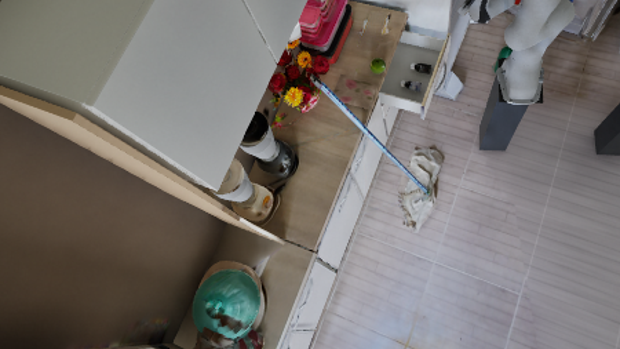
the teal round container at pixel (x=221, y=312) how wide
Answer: 0.8 ft.
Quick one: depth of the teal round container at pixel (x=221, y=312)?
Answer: 5.2 ft.
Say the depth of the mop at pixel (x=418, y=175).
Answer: 8.6 ft.
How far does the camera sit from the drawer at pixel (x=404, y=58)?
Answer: 7.5 ft.
